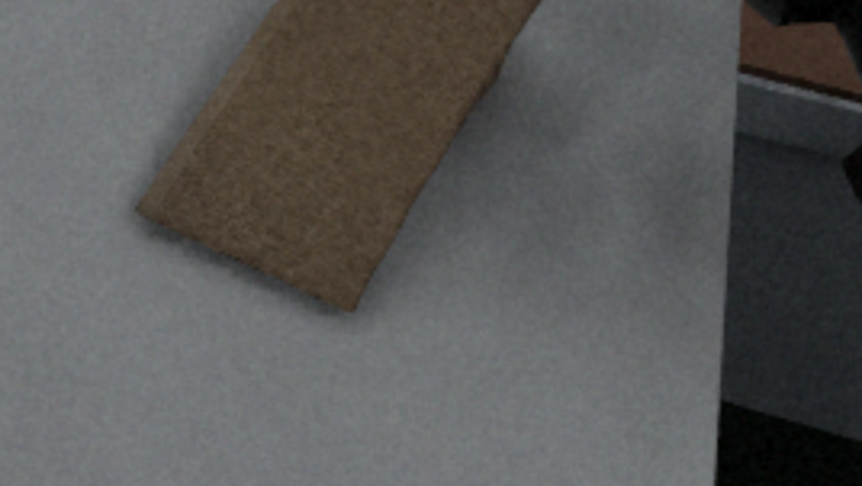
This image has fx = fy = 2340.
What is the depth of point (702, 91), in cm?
185.4
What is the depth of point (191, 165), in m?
1.634
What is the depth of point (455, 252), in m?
1.662
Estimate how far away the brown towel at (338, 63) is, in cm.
174.2
